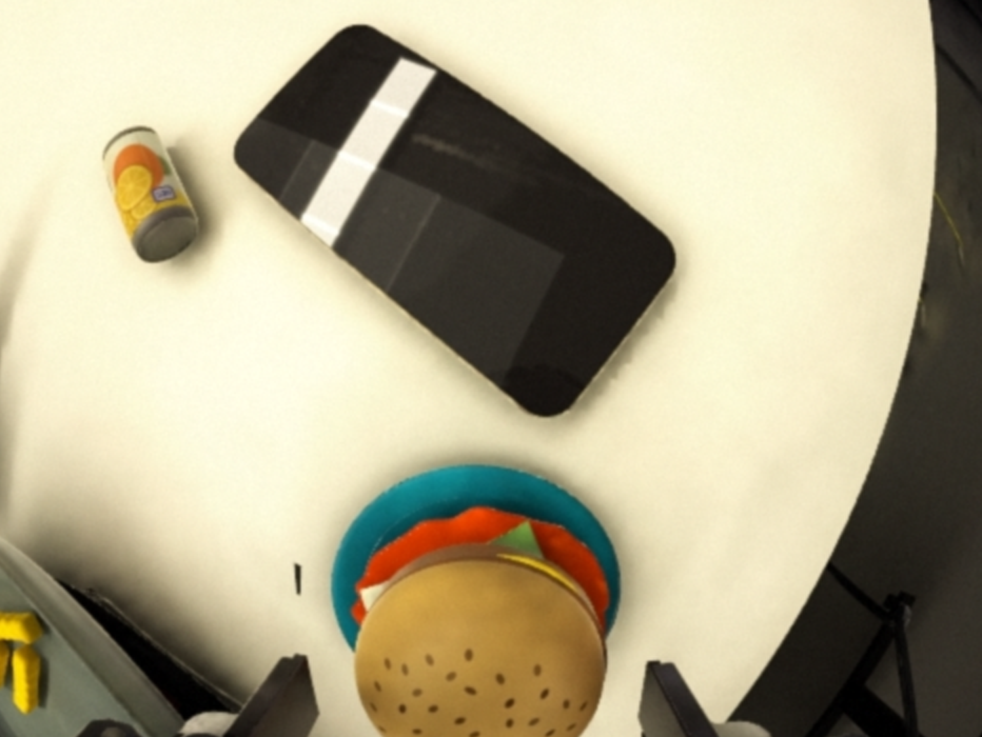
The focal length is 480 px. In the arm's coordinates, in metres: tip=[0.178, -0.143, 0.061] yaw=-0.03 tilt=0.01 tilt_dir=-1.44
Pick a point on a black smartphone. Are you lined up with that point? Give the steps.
Black smartphone: pixel (423, 145)
Going straight down, the gripper lands at: (479, 653)
Gap right in the image: about -0.020 m
Gap up in the image: about 0.154 m
Image right, in the arm's axes = (cos(yaw), sin(yaw)) = (cos(-0.03), sin(-0.03)) = (1.000, -0.030)
Image up, in the arm's axes = (-sin(yaw), cos(yaw)) = (0.030, 1.000)
Move = gap right * image right + gap up * image up = -0.020 * (1.000, -0.030) + 0.154 * (0.030, 1.000) = (-0.015, 0.155) m
Goal = tip + move = (0.178, -0.143) + (-0.015, 0.155) = (0.163, 0.012) m
Length of the move = sqrt((-0.015)^2 + 0.155^2) = 0.156 m
Lined up (within 0.02 m)? 0.156 >= 0.02, so no
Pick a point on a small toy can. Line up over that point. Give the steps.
Small toy can: pixel (162, 199)
Going straight down, the gripper lands at: (479, 653)
Gap right in the image: about -0.112 m
Gap up in the image: about 0.141 m
Image right, in the arm's axes = (cos(yaw), sin(yaw)) = (cos(-0.03), sin(-0.03)) = (1.000, -0.030)
Image up, in the arm's axes = (-sin(yaw), cos(yaw)) = (0.030, 1.000)
Move = gap right * image right + gap up * image up = -0.112 * (1.000, -0.030) + 0.141 * (0.030, 1.000) = (-0.108, 0.144) m
Goal = tip + move = (0.178, -0.143) + (-0.108, 0.144) = (0.070, 0.001) m
Length of the move = sqrt((-0.108)^2 + 0.144^2) = 0.180 m
Lined up to begin with (within 0.02 m)? 0.180 >= 0.02, so no
